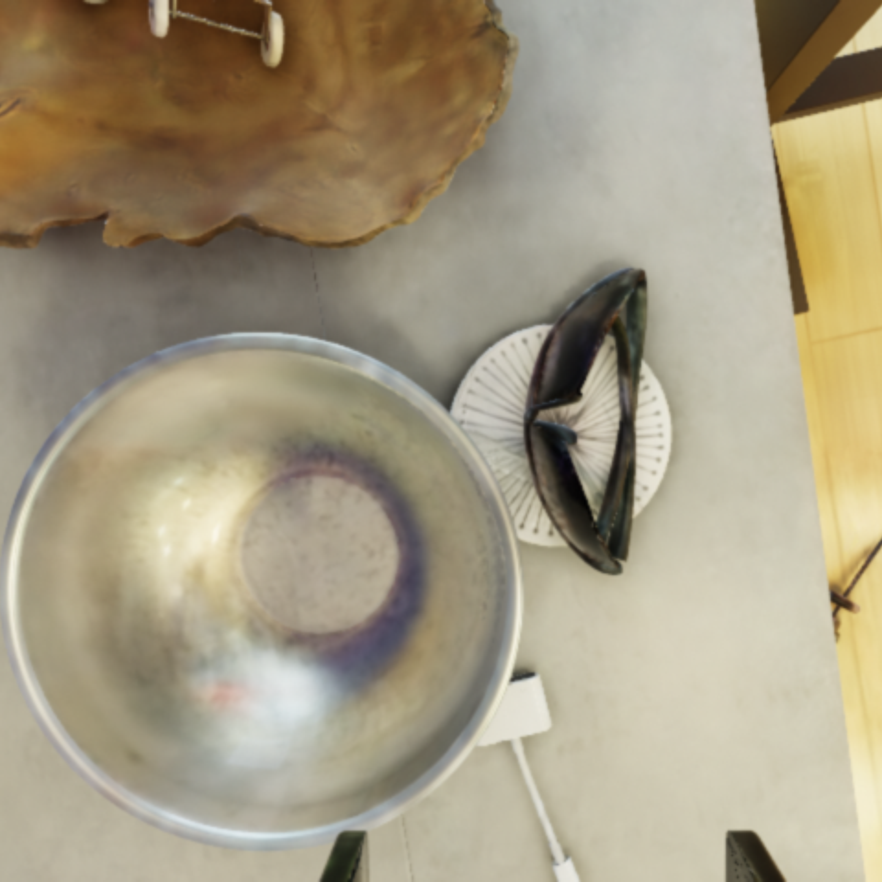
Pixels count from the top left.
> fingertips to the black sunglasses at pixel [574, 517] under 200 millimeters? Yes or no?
yes
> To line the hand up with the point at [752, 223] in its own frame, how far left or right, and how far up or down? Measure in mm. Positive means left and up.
(-107, 197)
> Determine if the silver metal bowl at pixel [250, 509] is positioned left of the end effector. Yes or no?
yes
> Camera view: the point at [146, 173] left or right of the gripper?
left
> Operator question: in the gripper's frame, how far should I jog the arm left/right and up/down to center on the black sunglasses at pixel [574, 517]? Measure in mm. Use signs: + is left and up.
(-20, 64)
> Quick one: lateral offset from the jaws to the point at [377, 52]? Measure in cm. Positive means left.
6.6
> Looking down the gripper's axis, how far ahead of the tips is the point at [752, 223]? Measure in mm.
152
